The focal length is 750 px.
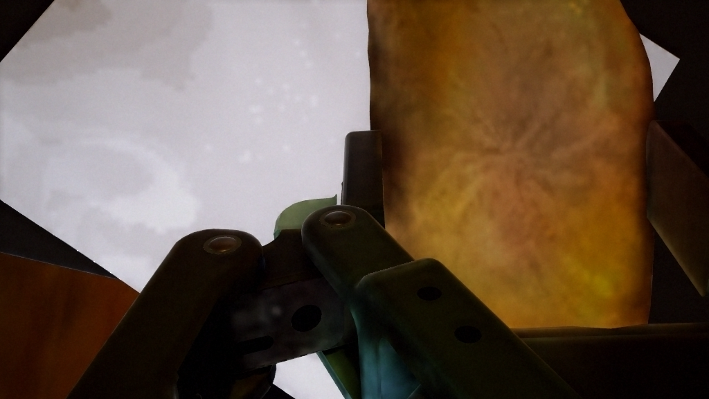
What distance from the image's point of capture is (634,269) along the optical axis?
16.3 centimetres

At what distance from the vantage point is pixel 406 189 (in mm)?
163

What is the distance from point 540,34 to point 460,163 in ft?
0.10

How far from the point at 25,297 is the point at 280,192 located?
87.7cm

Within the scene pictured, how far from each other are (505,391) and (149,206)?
0.620ft

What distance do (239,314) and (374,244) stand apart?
0.02 metres

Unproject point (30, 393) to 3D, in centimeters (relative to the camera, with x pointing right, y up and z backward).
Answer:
(-44.1, -26.4, -101.7)

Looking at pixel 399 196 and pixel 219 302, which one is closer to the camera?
pixel 219 302

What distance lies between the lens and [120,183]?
24.5 centimetres

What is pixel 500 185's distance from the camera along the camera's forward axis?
0.16m

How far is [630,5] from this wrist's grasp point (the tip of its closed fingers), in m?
0.11

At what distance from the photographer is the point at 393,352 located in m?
0.10

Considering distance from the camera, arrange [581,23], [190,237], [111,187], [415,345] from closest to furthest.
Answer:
1. [415,345]
2. [190,237]
3. [581,23]
4. [111,187]

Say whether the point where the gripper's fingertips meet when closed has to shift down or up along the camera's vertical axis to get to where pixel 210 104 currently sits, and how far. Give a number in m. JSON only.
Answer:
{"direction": "up", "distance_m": 0.022}

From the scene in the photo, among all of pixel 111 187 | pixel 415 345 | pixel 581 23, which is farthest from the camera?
pixel 111 187

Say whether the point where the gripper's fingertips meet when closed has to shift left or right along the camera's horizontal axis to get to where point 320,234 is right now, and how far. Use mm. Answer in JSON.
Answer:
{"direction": "left", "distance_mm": 40}

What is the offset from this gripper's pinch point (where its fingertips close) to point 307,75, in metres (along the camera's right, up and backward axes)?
(-0.050, 0.031, -0.076)

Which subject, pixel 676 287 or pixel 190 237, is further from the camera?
pixel 676 287

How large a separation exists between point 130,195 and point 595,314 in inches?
6.05

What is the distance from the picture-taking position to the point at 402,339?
0.294ft

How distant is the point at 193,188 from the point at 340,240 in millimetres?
142

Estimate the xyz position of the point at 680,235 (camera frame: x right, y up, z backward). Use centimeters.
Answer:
(6.3, -0.7, -14.5)

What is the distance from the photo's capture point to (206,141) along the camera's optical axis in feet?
0.80

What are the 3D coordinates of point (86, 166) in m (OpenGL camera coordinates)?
(-0.087, 0.011, -0.244)

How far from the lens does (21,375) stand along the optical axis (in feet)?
3.33

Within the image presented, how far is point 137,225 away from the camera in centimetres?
24.7

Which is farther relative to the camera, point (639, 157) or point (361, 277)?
point (639, 157)
